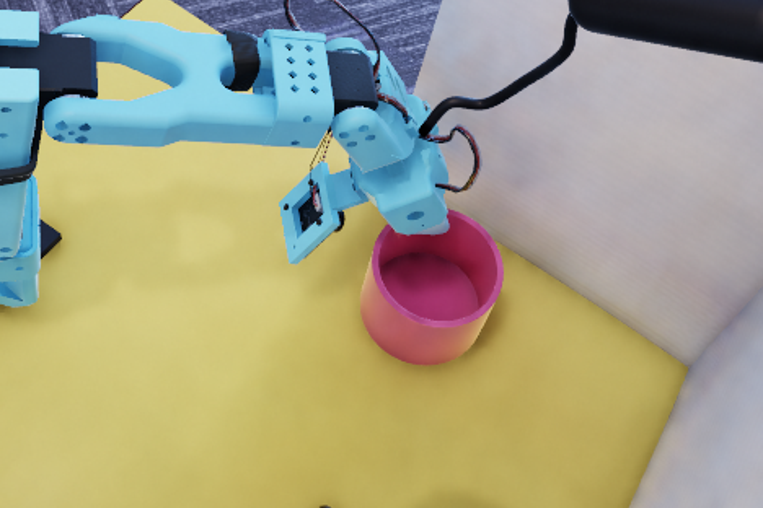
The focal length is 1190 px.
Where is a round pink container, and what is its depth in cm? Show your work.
Location: (408, 297)
Edge pixels: (393, 356), (463, 214)
Size in the image = sqrt((463 - 393)^2 + (356 - 214)^2) = 158 px
True size ≈ 9.7 cm
Depth = focal length * true size / size in the image = 1190 * 9.7 / 158 = 73.1 cm
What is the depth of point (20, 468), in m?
0.658
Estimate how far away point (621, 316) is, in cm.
77.2
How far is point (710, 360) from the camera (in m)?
0.709
